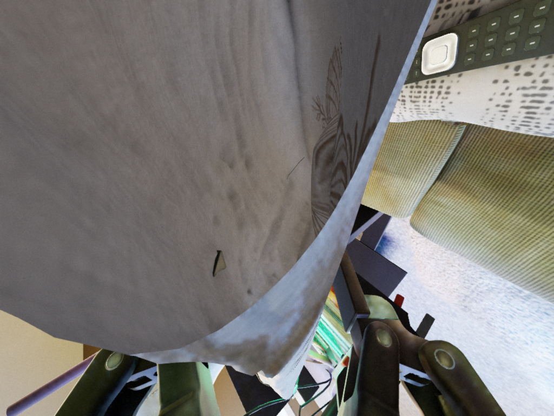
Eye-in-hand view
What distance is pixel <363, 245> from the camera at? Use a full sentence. From where the picture was taken, pixel <363, 245> is about 103.9 cm away.
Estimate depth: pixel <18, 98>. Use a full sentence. The picture puts pixel <18, 98> at a depth of 2.5 cm.
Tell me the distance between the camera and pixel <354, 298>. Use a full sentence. In this image, the depth of pixel <354, 298> is roughly 8.4 cm.
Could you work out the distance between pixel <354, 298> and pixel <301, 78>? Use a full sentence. The estimated distance from pixel <301, 78> to pixel <354, 298> is 37.6 cm.
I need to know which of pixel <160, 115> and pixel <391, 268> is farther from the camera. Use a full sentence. For pixel <160, 115> versus pixel <391, 268>, the deeper object is pixel <391, 268>.
